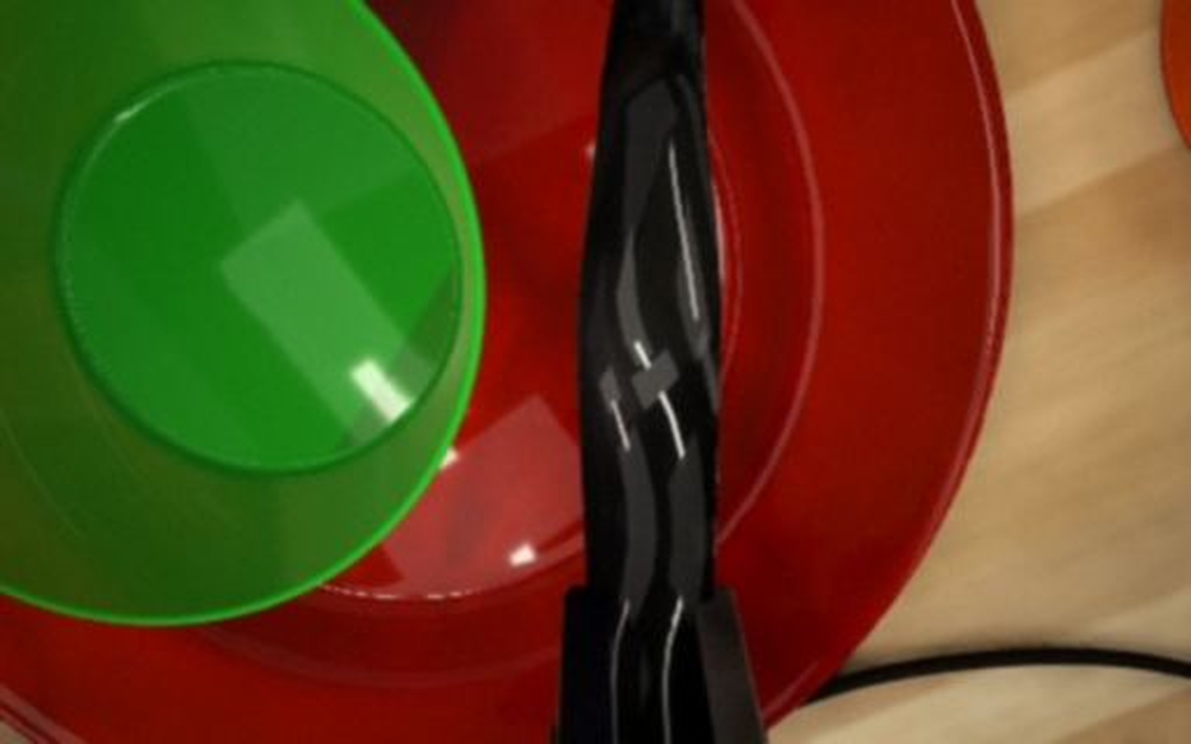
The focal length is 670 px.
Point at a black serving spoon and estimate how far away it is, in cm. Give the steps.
Position in the image: (636, 459)
Endpoints: (576, 372), (720, 372)
Size in the image = 720 - 576 = 144 px
Physical size ≈ 1.8 cm
Depth = focal length · physical size / size in the image = 670 · 1.8 / 144 = 8.4 cm
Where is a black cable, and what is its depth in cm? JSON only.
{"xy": [915, 668], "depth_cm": 16.9}
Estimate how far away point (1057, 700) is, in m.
0.175
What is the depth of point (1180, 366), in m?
0.162
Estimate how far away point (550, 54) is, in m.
0.150
